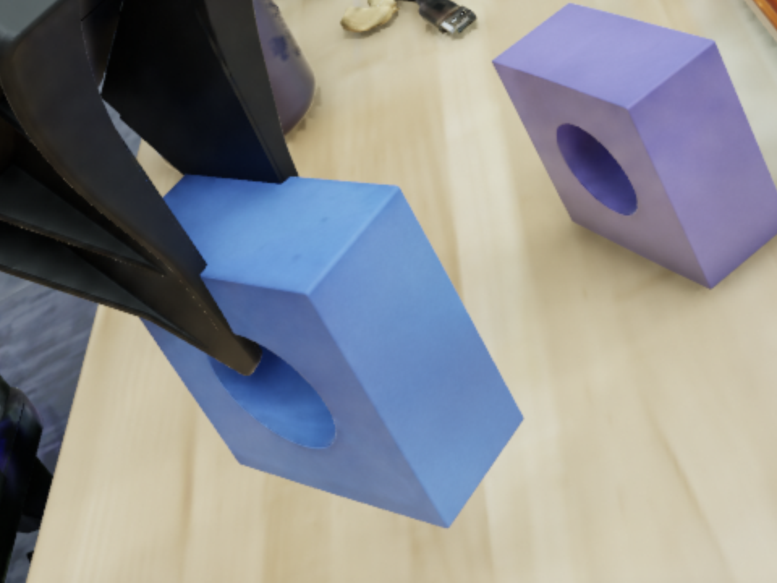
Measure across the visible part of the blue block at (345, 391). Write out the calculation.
Actual span: about 9.3 cm
Endpoints: (228, 178), (416, 519)
Span in the image = sqrt((416 - 228)^2 + (519 - 178)^2) = 389 px
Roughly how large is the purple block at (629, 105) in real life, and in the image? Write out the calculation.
Actual span: about 10.3 cm
Endpoints: (579, 4), (718, 283)
Span in the image = sqrt((718 - 579)^2 + (283 - 4)^2) = 312 px
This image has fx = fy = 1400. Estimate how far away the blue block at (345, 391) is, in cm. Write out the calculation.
Depth = focal length * actual span / span in the image = 1400 * 9.3 / 389 = 33.5 cm
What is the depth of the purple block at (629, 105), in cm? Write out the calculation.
Depth = focal length * actual span / span in the image = 1400 * 10.3 / 312 = 46.2 cm
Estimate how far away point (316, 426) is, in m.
0.349
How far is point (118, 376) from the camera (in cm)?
58.6
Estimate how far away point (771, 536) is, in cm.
36.4
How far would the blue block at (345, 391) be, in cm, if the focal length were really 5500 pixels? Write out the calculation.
Depth = focal length * actual span / span in the image = 5500 * 9.3 / 389 = 131.5 cm
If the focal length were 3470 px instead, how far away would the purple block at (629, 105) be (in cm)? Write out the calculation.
Depth = focal length * actual span / span in the image = 3470 * 10.3 / 312 = 114.6 cm
